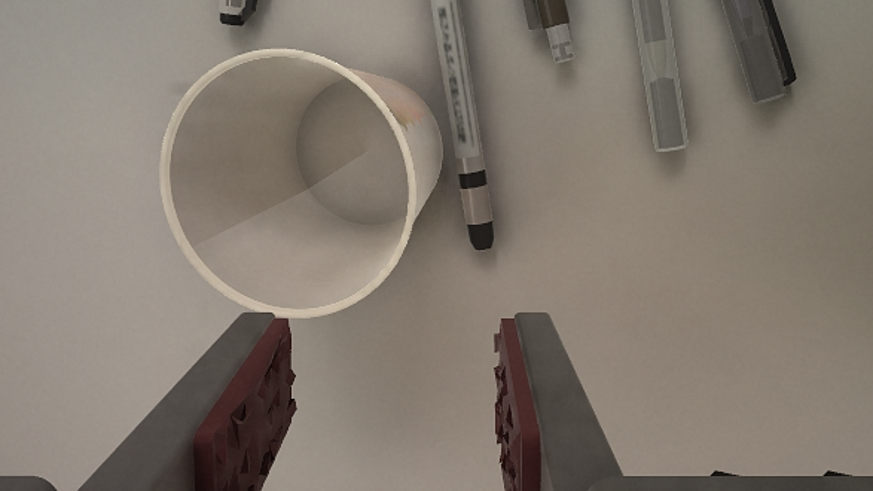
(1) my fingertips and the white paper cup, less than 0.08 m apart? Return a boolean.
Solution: False
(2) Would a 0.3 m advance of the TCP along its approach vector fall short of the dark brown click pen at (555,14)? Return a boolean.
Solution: False
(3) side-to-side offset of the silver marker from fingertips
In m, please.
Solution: 0.01 m to the right to line up with the silver marker.
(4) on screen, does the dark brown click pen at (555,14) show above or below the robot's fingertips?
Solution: The dark brown click pen at (555,14) appears above the robot's fingertips in the picture.
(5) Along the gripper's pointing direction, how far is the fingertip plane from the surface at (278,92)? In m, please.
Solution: 0.13 m more.
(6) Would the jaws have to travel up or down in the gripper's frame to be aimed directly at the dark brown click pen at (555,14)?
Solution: In the tool frame, the vertical direction toward the dark brown click pen at (555,14) is up.
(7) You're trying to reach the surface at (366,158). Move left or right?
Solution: left
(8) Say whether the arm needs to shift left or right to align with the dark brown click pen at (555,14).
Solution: It's right for the dark brown click pen at (555,14).
